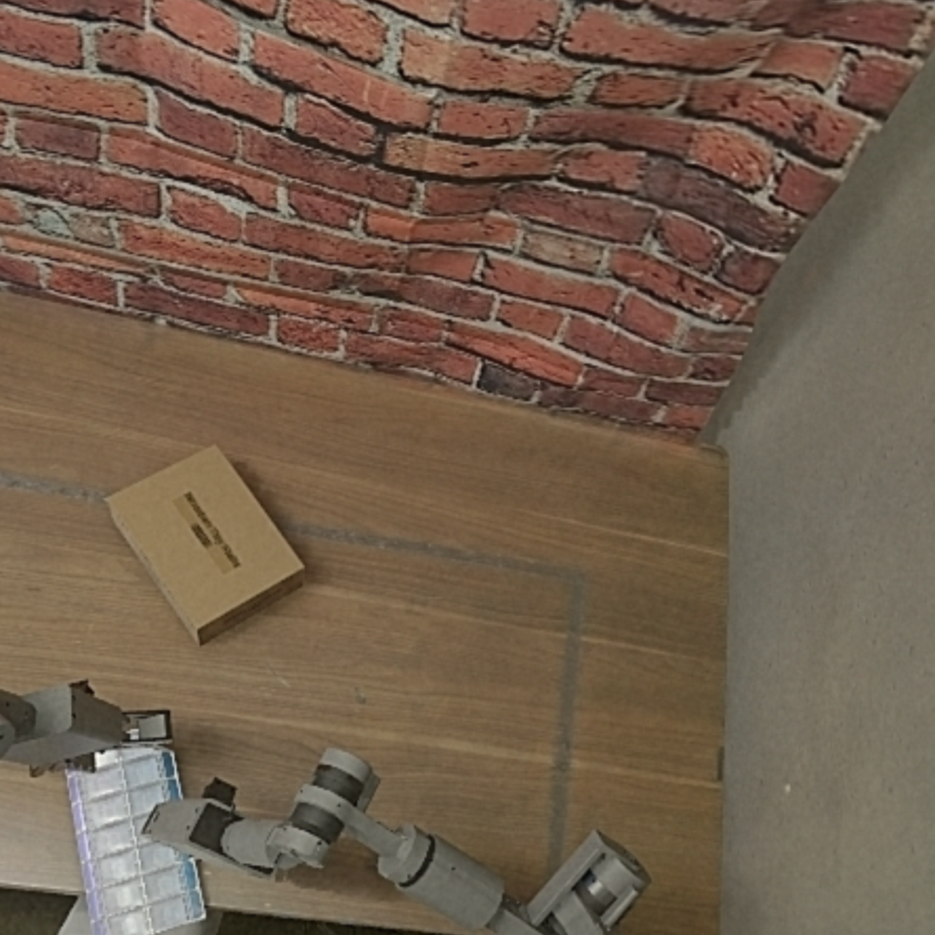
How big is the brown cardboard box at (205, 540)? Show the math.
True size ≈ 21.2 cm
Endpoints: (159, 472), (256, 613)
Apparent size = √((256 − 159)² + (613 − 472)²) = 171 px
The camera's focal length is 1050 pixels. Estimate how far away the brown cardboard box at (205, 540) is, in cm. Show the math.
Distance from the camera = focal length × true size / apparent size = 1050 × 21.2 / 171 = 130.2 cm
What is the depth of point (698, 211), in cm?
125.1
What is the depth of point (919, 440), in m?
1.110
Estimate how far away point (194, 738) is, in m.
1.248
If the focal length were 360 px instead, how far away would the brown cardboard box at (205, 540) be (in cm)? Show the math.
Distance from the camera = focal length × true size / apparent size = 360 × 21.2 / 171 = 44.6 cm
